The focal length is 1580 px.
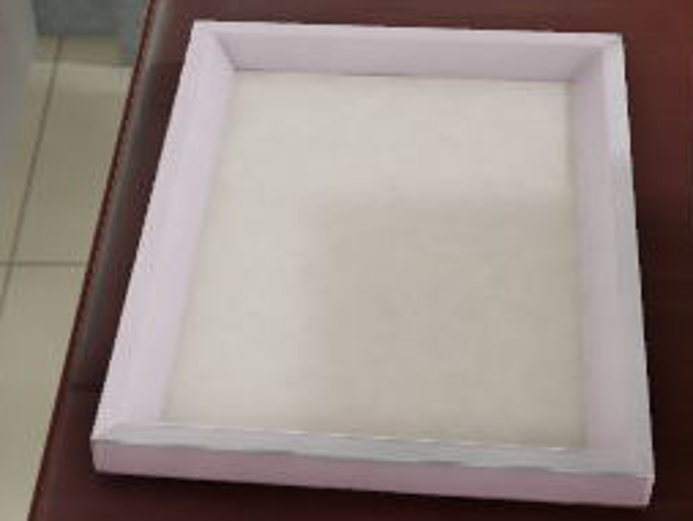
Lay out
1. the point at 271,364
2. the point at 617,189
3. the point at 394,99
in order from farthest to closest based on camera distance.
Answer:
the point at 394,99 > the point at 617,189 > the point at 271,364

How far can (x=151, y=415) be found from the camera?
40.3 centimetres

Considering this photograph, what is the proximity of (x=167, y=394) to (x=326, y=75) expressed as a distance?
146 millimetres

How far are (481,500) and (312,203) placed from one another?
116 mm

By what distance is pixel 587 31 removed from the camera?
54.0 cm

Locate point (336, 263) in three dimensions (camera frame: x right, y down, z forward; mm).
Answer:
(-3, 1, 450)

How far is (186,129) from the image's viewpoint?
18.89 inches

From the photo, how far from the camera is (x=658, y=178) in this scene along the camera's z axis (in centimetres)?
48.4

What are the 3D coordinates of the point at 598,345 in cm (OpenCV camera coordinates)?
(6.6, 2.2, 42.0)

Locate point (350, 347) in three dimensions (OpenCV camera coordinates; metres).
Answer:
(0.001, 0.023, 0.426)

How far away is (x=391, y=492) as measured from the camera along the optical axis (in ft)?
1.295

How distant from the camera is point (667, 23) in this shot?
1.783 feet

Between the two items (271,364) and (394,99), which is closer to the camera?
(271,364)

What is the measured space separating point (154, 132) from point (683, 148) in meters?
0.164

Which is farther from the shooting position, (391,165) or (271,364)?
(391,165)

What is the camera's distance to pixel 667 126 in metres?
0.503

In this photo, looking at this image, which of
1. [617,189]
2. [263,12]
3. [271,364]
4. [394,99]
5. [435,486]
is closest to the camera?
[435,486]

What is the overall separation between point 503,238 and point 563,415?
2.70 inches

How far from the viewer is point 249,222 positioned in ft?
1.519

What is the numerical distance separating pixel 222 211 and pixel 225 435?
3.79 inches

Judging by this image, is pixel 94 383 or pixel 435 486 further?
pixel 94 383

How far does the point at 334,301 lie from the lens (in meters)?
0.439

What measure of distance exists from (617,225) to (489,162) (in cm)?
5.2
